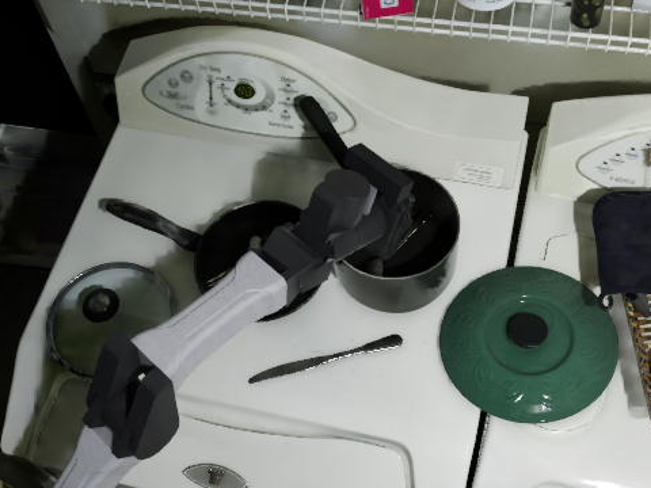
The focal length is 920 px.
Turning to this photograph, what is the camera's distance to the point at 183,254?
4.659ft

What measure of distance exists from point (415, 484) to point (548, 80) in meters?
0.857

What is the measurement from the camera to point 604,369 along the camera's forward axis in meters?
1.243

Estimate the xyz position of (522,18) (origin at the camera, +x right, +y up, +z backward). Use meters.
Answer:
(0.347, 0.397, -1.611)

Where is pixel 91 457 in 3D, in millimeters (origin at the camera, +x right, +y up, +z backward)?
(-261, -239, -1027)

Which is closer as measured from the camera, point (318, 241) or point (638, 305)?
point (318, 241)

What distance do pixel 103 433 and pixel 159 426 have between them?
0.076m

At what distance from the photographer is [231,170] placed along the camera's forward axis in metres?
1.493

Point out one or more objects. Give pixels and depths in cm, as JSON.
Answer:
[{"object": "green lid", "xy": [495, 346], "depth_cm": 127.2}, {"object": "dark cloth", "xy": [635, 220], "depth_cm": 126.2}, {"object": "silver knife", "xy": [373, 346], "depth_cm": 131.2}, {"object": "black frying pan", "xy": [252, 220], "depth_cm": 142.7}]

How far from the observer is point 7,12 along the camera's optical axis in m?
2.745

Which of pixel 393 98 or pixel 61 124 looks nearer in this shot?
pixel 393 98

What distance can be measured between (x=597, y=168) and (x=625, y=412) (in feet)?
1.189

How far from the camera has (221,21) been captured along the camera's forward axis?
178.0 centimetres

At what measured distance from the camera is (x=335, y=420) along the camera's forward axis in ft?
4.173

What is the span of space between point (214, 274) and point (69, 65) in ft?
2.829

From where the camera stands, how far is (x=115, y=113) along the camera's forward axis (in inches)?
81.52

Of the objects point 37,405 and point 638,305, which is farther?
point 37,405

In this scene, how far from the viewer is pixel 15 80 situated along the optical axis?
2607mm
